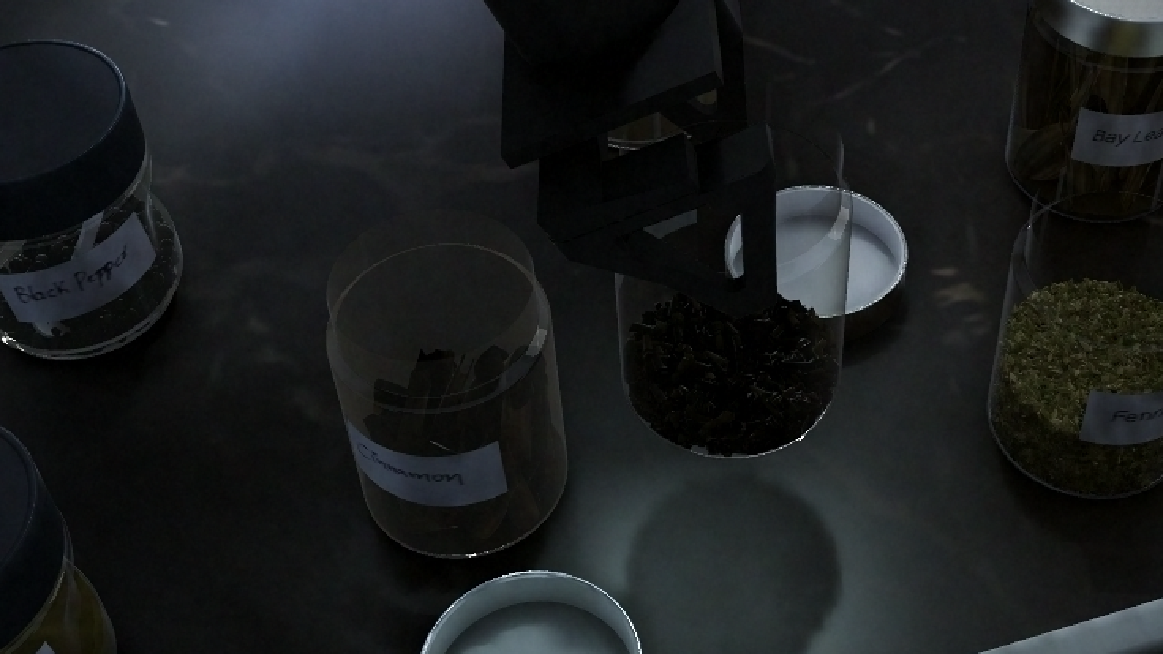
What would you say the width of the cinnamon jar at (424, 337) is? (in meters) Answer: 0.077
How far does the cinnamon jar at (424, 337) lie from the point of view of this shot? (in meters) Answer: 0.668
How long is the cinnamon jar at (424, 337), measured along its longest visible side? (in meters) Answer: 0.130
